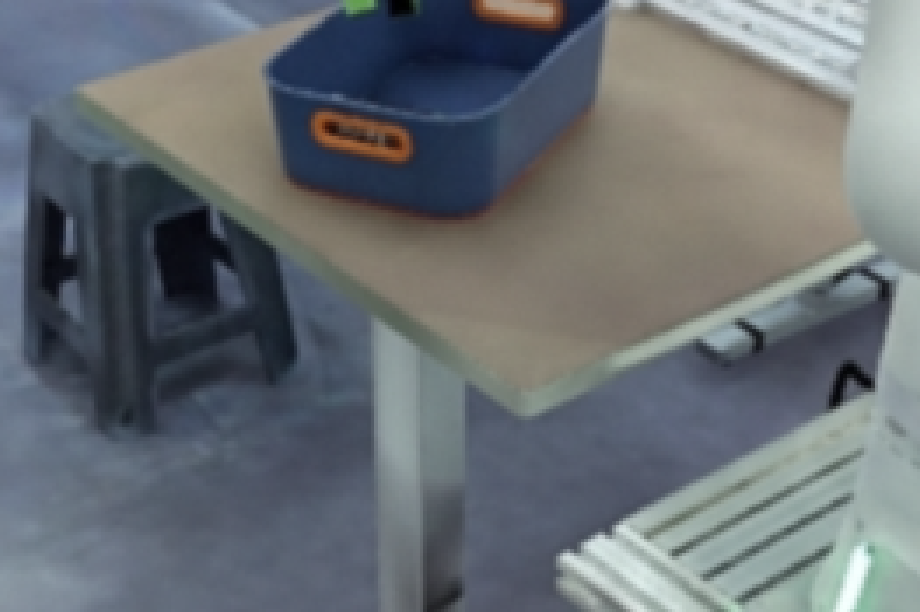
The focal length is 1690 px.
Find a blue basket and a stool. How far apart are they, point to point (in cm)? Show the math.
Blue basket: at (432, 54), depth ≈ 146.8 cm
Stool: at (124, 215), depth ≈ 240.2 cm
Offset in the image plane ≈ 36.7 cm
Depth offset = 240.2 − 146.8 = 93.4 cm
Total distance = √(offset in the image plane² + depth offset²) = √(36.7² + 93.4²) = 100.4 cm
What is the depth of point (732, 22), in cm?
149.2
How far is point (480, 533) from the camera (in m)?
2.342
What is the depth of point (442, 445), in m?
1.446
